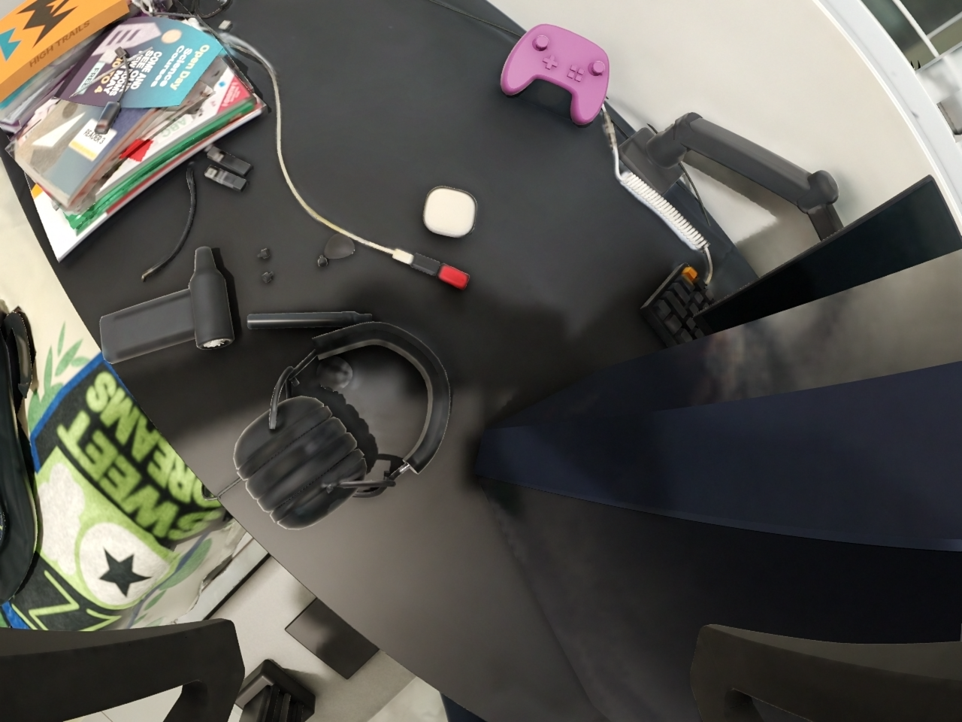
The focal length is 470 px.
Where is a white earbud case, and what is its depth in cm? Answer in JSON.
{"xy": [447, 219], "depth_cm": 49.7}
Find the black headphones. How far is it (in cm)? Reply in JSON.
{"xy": [285, 472], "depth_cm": 34.3}
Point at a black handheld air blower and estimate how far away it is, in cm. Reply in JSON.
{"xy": [210, 323], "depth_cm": 39.1}
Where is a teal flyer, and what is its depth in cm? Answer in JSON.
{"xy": [171, 51], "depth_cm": 37.8}
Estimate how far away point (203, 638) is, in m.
0.061
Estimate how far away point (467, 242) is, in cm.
52.1
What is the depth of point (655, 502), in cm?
18.5
